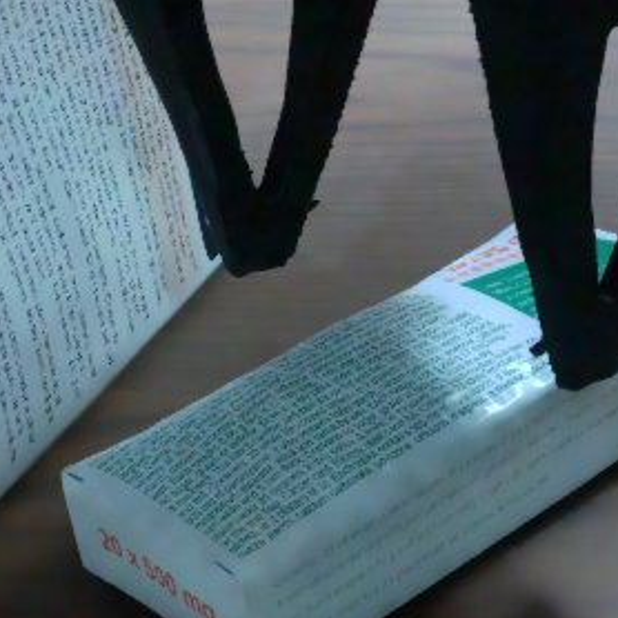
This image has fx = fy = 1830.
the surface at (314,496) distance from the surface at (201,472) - 21 millimeters.
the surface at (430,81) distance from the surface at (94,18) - 180 millimeters.
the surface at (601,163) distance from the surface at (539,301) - 192 millimeters.
